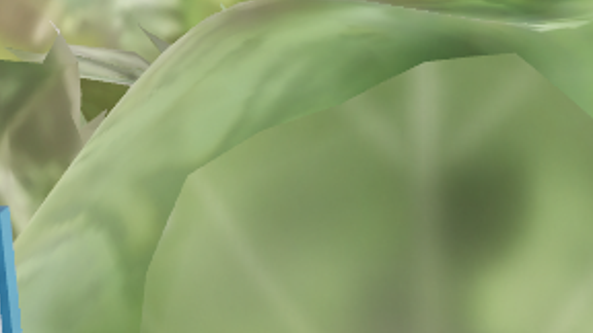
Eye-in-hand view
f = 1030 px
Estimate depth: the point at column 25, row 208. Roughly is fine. I'd estimate 16 cm.
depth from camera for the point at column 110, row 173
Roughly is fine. 12 cm, roughly.
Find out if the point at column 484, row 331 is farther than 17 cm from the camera no
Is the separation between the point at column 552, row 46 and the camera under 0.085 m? no
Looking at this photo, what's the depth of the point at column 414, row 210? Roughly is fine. The point at column 414, row 210 sits about 9 cm away.
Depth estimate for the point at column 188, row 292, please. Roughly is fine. Close to 9 cm.
